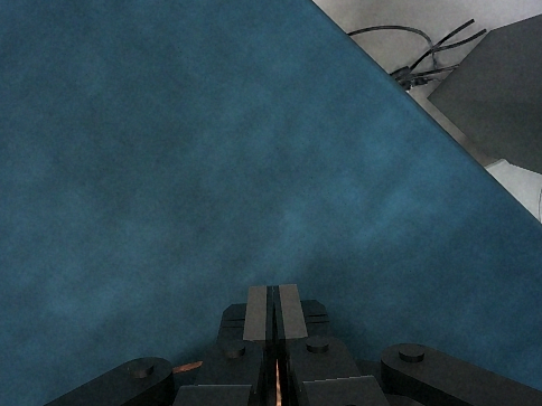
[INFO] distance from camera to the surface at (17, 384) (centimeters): 20.4
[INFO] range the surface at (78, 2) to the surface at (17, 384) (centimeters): 14.0
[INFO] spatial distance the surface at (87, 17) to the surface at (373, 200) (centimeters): 11.1
